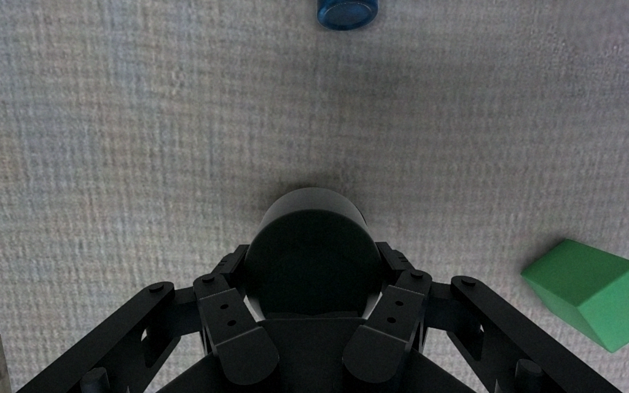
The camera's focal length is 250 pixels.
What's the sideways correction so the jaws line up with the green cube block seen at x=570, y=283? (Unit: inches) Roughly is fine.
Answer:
8in right
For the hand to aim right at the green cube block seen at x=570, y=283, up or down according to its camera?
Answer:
down
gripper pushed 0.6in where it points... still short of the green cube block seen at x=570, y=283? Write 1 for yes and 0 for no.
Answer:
1
